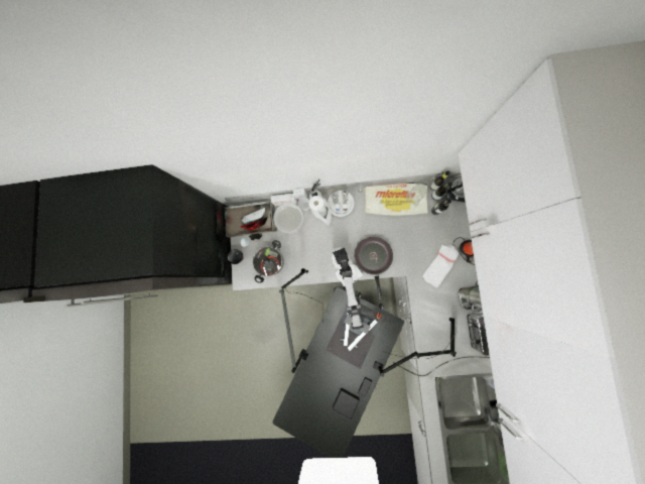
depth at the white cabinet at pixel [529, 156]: 109 cm
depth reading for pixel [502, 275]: 136 cm
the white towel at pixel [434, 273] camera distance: 212 cm
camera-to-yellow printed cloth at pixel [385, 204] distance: 223 cm
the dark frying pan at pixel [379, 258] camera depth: 218 cm
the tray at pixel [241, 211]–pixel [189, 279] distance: 75 cm
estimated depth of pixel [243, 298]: 319 cm
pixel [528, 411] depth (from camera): 126 cm
